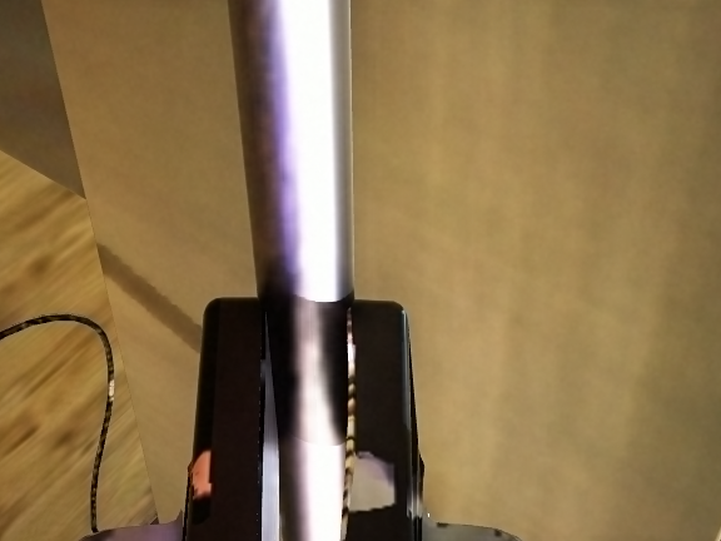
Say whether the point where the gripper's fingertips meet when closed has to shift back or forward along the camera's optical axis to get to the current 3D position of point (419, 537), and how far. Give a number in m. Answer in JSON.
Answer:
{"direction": "back", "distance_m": 0.027}

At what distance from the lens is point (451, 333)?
15.3 cm

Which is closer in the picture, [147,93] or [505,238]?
[505,238]

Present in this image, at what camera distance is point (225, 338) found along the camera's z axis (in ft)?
0.38

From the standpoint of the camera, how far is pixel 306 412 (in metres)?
0.13

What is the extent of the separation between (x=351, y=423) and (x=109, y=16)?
80 mm

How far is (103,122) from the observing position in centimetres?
17.7

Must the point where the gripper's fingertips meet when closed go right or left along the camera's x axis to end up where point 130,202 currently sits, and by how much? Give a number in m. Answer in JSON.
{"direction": "left", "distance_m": 0.032}

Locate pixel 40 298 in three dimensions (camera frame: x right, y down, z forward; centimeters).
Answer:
(-36.6, 3.2, 128.7)

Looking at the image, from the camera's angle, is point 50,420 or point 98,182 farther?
point 50,420

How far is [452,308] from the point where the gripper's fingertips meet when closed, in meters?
0.03

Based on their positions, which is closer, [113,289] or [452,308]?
[452,308]

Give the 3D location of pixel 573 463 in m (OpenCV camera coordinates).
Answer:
(0.029, 0.026, 0.153)

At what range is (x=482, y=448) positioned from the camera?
16.5cm

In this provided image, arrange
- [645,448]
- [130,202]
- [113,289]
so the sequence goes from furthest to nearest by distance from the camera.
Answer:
[113,289] → [130,202] → [645,448]

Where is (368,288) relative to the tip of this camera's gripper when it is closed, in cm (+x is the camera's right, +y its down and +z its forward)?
(0.7, -0.7, 3.0)

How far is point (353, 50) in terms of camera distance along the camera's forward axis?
13.2 cm

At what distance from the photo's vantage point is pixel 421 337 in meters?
0.16

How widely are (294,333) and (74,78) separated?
77 mm

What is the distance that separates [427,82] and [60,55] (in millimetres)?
71

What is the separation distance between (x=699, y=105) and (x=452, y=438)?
0.07 m

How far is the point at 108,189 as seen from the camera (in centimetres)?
18.8

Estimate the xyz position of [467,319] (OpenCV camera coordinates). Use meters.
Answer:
(0.014, 0.007, 0.149)

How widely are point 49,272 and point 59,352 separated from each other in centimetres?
12.6

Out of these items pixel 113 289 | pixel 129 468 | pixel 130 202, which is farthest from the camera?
pixel 129 468

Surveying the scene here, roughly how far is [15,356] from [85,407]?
18.3 centimetres

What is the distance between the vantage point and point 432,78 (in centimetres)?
12.7
